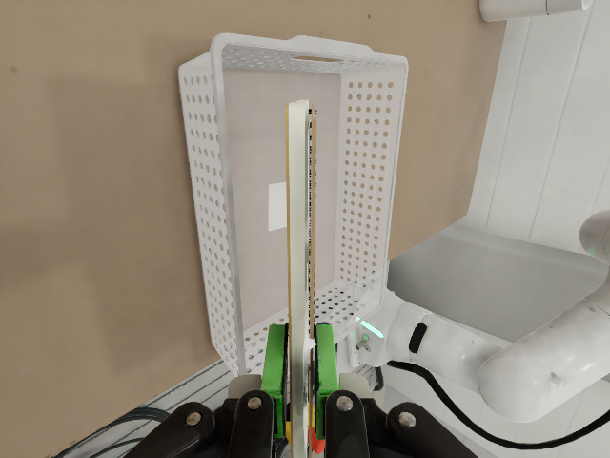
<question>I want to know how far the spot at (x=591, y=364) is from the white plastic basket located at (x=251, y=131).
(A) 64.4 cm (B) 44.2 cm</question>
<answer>(A)</answer>
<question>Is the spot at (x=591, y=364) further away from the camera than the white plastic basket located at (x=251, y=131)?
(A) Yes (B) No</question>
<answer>(A)</answer>
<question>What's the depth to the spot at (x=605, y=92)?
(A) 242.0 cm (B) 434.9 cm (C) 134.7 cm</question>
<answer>(C)</answer>
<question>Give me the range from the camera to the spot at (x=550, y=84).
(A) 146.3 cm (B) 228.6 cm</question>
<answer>(A)</answer>
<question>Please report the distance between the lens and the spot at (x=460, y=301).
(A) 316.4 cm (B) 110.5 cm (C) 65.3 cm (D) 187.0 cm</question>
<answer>(D)</answer>
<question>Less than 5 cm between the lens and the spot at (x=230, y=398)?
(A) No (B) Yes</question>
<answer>(A)</answer>
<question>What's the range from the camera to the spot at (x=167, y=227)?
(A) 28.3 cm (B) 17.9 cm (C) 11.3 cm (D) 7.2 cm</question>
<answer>(A)</answer>
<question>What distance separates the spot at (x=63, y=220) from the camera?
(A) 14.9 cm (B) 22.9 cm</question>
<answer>(B)</answer>
